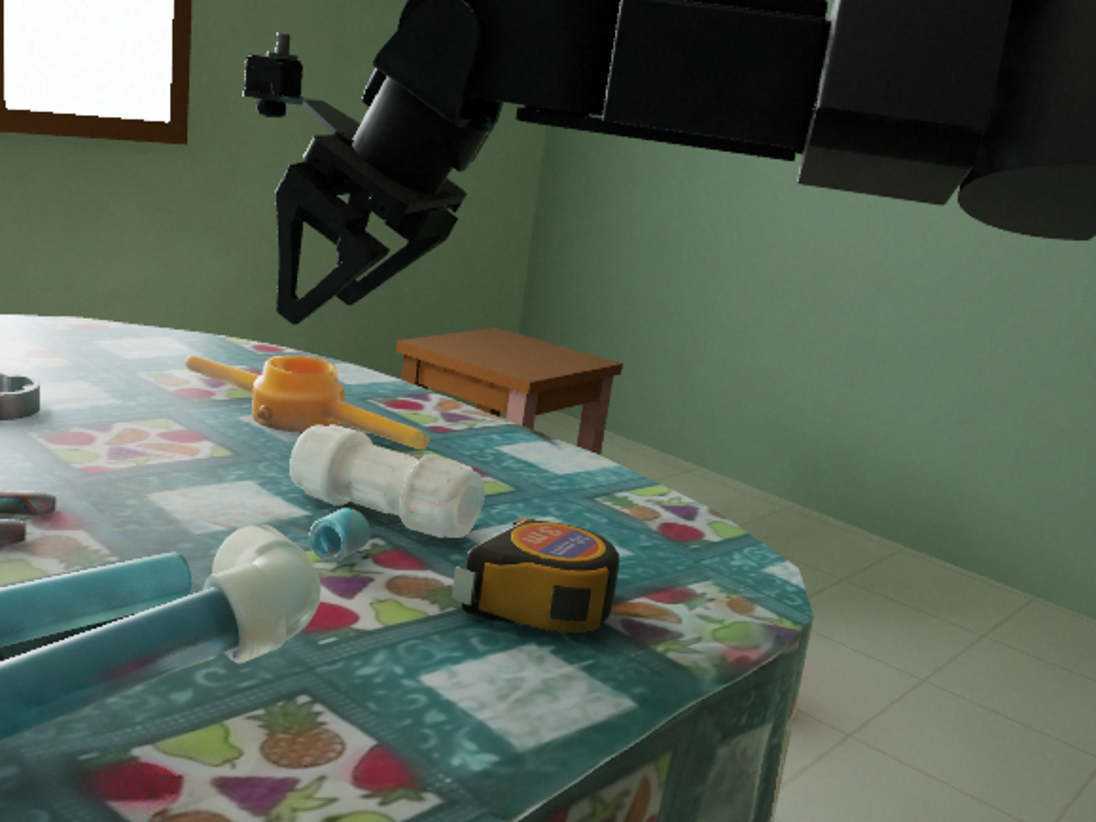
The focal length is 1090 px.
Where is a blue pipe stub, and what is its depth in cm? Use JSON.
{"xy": [328, 536], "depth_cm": 51.8}
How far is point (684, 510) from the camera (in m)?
0.64
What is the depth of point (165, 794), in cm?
33.5
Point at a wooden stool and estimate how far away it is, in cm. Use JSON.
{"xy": [544, 374], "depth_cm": 225.6}
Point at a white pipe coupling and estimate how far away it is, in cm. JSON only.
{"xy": [341, 457], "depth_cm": 56.1}
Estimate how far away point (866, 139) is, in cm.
51.9
